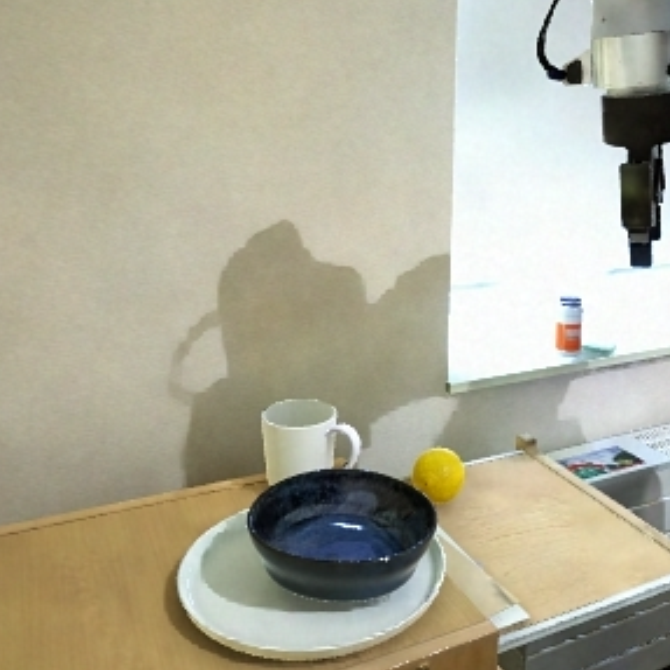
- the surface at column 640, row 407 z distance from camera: 140.3 cm.
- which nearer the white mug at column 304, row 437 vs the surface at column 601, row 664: The white mug at column 304, row 437.
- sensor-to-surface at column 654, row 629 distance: 138.5 cm.
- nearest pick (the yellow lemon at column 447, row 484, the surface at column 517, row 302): The yellow lemon at column 447, row 484.
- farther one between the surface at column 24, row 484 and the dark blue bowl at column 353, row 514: The surface at column 24, row 484.
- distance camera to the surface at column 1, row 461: 100.4 cm.
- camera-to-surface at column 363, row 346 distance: 114.5 cm.
